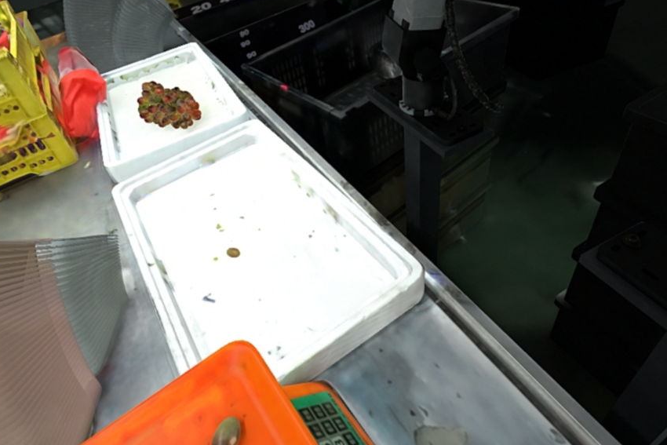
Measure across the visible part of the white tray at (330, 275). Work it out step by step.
Physical size ≈ 30.0 cm
Opposite edges: (155, 310), (361, 210)
Size in the image = √((361 - 155)² + (310 - 210)²) = 229 px
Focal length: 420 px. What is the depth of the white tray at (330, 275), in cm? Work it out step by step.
Depth = focal length × physical size / size in the image = 420 × 30.0 / 229 = 55.0 cm
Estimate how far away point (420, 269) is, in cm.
49.8
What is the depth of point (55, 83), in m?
1.127
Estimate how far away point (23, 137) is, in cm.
85.9
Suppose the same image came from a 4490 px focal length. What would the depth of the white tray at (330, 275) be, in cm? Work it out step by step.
Depth = focal length × physical size / size in the image = 4490 × 30.0 / 229 = 588.2 cm
